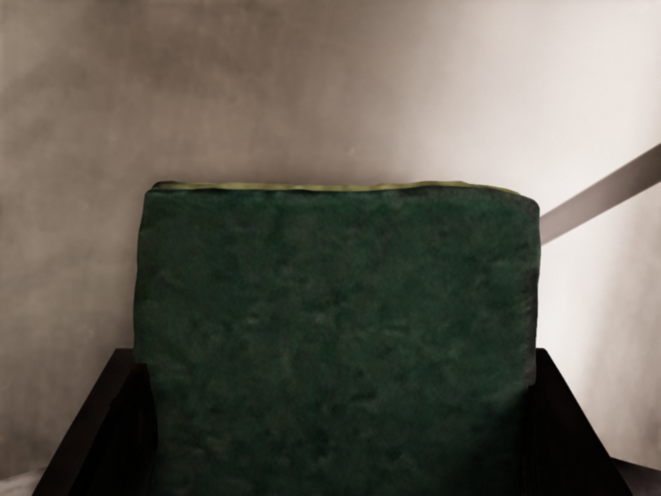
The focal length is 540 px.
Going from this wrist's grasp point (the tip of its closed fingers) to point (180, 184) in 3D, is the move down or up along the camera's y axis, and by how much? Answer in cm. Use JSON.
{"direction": "up", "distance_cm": 3.6}

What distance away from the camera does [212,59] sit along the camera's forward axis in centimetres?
13.0

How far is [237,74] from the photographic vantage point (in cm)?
13.0

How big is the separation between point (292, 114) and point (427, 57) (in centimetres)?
3.5

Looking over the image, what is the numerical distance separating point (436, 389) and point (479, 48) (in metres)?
0.085

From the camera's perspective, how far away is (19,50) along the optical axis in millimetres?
128

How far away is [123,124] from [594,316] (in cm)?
12.8

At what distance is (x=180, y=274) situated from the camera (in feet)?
0.304

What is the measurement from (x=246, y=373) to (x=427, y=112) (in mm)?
78

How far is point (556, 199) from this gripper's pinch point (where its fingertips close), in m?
0.072

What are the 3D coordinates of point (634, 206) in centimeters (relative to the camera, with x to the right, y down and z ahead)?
(7.8, -1.1, 14.0)

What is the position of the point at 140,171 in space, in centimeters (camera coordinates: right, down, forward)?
(-4.6, -1.9, 13.2)

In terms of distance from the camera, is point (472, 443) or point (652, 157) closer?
point (472, 443)

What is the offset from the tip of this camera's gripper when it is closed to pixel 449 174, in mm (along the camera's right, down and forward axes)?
(29, -43, 25)

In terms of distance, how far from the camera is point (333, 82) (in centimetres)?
13.1

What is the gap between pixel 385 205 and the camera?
0.089 m

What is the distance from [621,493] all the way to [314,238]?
2.21 inches

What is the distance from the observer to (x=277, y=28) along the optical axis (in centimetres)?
13.0

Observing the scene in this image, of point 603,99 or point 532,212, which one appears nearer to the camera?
point 532,212

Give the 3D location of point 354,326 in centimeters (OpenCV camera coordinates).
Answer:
(0.4, 1.3, 9.0)

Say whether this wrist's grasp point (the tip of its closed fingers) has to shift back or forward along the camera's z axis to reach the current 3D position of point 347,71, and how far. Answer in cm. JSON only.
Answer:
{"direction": "forward", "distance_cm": 2.2}

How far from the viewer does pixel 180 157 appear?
13.2 cm

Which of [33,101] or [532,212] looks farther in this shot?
[33,101]

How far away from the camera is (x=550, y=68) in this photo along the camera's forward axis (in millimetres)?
133
